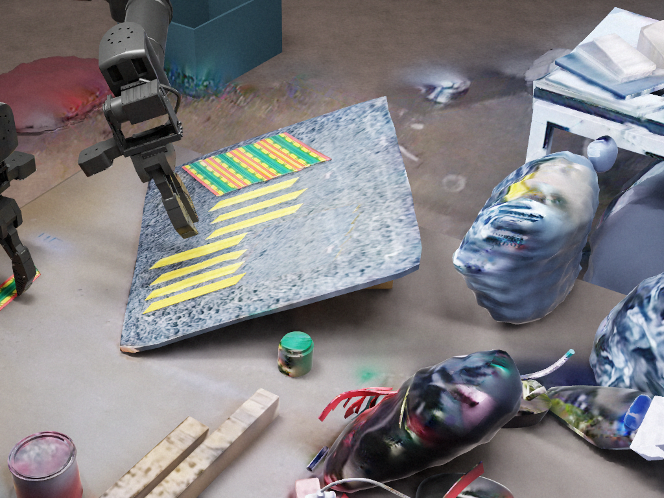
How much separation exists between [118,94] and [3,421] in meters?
0.538

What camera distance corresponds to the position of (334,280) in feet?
5.329

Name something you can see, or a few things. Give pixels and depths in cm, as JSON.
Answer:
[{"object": "grey speckled mat", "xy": [361, 207], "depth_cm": 176.2}, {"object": "black bag", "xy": [431, 422], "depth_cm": 134.4}, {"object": "yellow strip", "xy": [212, 260], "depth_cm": 177.1}, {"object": "wood slat", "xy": [255, 412], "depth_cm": 150.5}]

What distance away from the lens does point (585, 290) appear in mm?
1838

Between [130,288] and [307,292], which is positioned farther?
[130,288]

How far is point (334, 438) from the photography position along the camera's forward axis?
152.1 cm

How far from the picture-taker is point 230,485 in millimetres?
1440

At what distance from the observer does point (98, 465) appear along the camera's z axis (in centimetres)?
146.7

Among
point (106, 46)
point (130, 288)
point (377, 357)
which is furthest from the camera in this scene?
point (130, 288)

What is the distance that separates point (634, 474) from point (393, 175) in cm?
66.8

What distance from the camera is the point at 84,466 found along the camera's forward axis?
146.4cm

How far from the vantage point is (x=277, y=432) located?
5.015 ft

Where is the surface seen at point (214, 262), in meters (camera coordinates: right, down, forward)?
(-0.208, 0.024, 1.766)

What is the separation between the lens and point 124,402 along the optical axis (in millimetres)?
1575

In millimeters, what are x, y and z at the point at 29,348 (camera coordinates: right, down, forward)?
(-508, 167, 1676)

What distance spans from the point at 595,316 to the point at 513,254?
290 mm

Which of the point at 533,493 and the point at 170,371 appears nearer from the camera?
the point at 533,493

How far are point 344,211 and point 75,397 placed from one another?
55.7 centimetres
